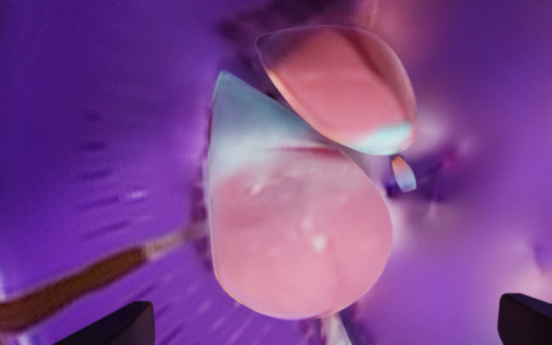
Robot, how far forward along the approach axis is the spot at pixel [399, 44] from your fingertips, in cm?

about 8.8 cm

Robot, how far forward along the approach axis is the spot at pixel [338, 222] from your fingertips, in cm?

about 4.5 cm

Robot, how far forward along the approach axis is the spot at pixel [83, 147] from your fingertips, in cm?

about 5.0 cm

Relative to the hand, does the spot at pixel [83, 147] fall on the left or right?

left

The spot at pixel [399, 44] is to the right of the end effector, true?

yes

